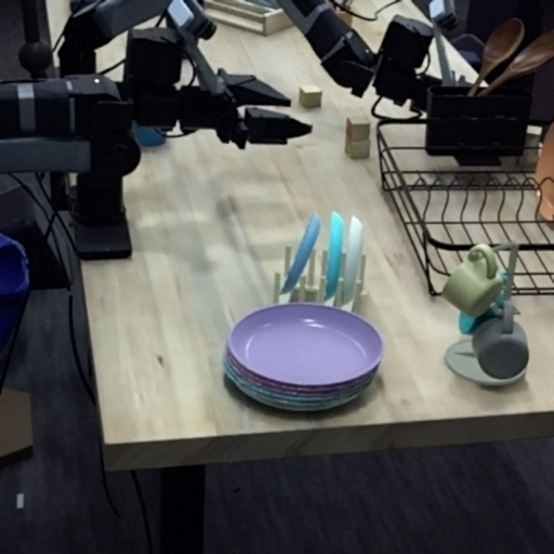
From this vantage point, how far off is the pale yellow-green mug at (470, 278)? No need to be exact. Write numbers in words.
One hundred forty-four centimetres.
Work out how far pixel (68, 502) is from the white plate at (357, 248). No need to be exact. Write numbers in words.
One hundred twenty-six centimetres.
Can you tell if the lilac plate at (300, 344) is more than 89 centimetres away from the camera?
Yep.
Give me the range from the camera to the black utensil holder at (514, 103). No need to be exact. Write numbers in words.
One hundred ninety-five centimetres.
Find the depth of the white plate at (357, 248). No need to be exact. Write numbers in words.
One hundred fifty-six centimetres.
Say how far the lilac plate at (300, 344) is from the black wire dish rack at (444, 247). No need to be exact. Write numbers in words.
Twenty-three centimetres.
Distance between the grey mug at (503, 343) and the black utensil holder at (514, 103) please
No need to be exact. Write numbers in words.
Sixty centimetres.
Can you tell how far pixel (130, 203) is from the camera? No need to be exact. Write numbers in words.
One hundred eighty-six centimetres.
